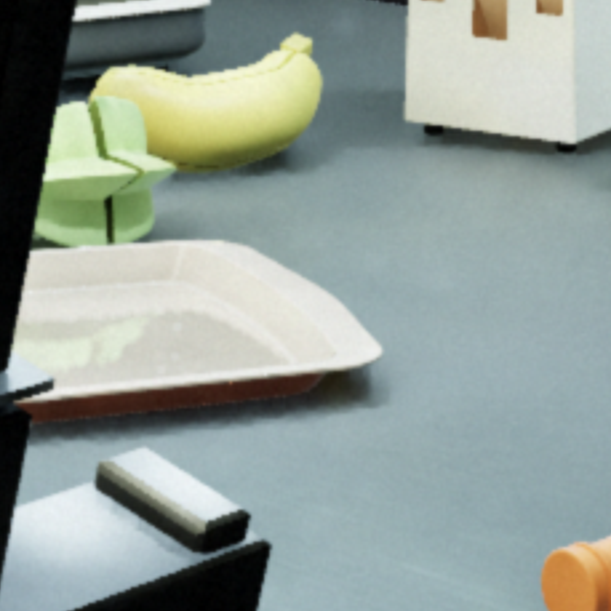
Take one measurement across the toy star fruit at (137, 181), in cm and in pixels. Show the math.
True size ≈ 4.7 cm
Edges: (126, 98), (145, 234)
Size in the image = √((145 − 126)² + (234 − 98)²) = 137 px
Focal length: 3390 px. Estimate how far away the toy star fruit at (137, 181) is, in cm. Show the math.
Depth = focal length × true size ÷ size in the image = 3390 × 4.7 ÷ 137 = 116.3 cm
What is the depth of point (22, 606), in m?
0.41
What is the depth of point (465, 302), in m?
1.09
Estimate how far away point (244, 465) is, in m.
0.92
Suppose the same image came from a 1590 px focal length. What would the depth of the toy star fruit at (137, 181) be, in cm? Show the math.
Depth = focal length × true size ÷ size in the image = 1590 × 4.7 ÷ 137 = 54.5 cm
